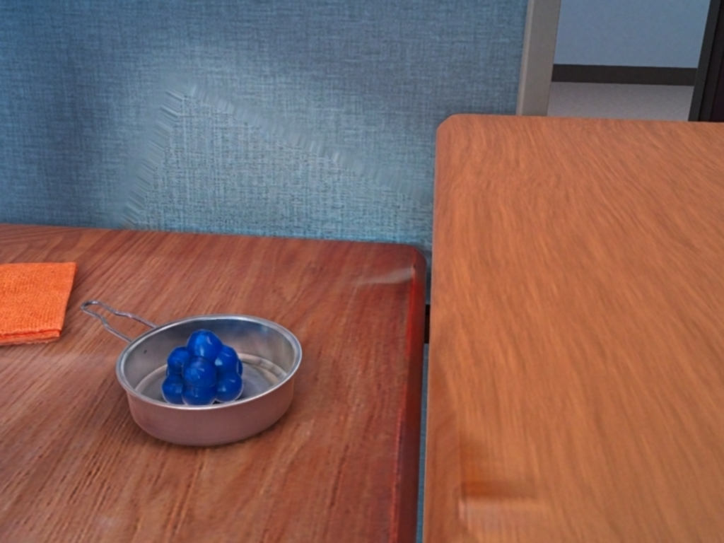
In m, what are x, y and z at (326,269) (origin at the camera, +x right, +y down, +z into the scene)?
(-0.028, -0.002, 0.607)

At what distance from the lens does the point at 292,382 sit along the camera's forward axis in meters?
0.428

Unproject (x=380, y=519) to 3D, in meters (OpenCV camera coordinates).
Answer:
(0.008, 0.113, 0.357)

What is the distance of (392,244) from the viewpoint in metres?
0.653

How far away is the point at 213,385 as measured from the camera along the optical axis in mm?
427

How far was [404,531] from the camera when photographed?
1.164 ft

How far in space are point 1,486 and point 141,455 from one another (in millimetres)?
65

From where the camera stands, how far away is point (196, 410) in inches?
15.25

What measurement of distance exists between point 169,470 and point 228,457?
0.096 ft

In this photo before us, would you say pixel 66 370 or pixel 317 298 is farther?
pixel 317 298

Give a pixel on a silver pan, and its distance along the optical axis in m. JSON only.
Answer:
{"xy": [220, 424], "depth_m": 0.394}

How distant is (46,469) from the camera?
386 millimetres

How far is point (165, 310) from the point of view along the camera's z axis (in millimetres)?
541

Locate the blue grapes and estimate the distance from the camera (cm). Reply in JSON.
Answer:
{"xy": [203, 361], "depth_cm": 42.2}

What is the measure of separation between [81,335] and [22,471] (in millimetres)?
136

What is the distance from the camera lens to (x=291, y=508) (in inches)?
14.29

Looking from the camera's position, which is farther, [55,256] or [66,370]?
[55,256]

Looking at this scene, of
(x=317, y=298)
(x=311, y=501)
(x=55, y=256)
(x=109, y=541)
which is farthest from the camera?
(x=55, y=256)

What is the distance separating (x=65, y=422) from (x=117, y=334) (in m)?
0.062
